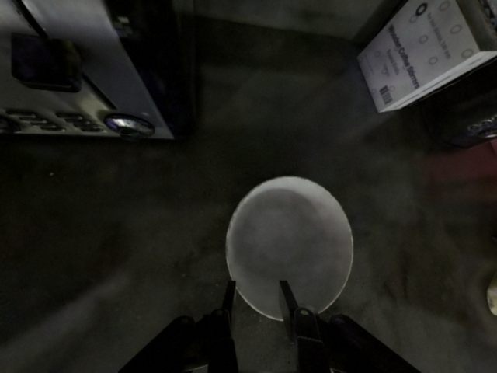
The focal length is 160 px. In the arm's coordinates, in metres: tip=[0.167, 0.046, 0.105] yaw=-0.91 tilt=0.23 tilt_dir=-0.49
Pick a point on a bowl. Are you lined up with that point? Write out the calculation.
Bowl: pixel (296, 245)
Where the gripper would land: (241, 261)
Gap right in the picture: about 0.095 m
Gap up in the picture: about 0.016 m
Picture right, in the arm's axes = (cos(yaw), sin(yaw)) = (cos(-0.91), sin(-0.91)) = (0.614, -0.790)
Picture up, in the arm's axes = (-sin(yaw), cos(yaw)) = (0.790, 0.614)
Move = gap right * picture right + gap up * picture up = 0.095 * (0.614, -0.790) + 0.016 * (0.790, 0.614) = (0.071, -0.065) m
Target = tip + move = (0.167, 0.046) + (0.071, -0.065) = (0.238, -0.019) m
Distance to move = sqrt(0.071^2 + (-0.065)^2) = 0.096 m
Lined up (within 0.02 m)? 0.096 >= 0.02, so no
